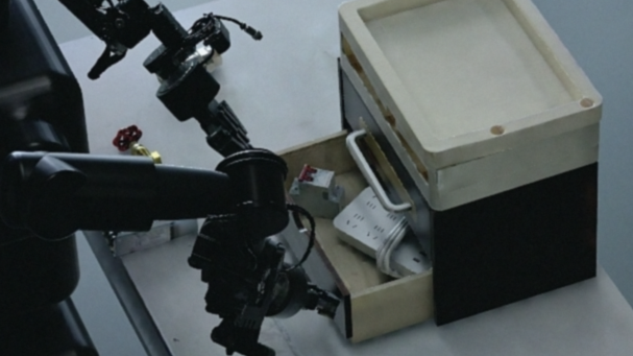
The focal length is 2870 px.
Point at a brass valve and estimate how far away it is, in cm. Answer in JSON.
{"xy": [130, 141], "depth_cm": 418.1}
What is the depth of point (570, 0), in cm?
567.3
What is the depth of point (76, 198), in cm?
332.2
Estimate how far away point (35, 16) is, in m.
3.508
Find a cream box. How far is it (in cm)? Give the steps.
Location: (502, 111)
Opposite edges: (371, 113), (568, 50)
Span in pixels = √((568 - 371)² + (113 - 50)²) = 207 px
Real span ≈ 28.1 cm
Depth = focal length × real span / span in pixels = 2870 × 28.1 / 207 = 389.6 cm
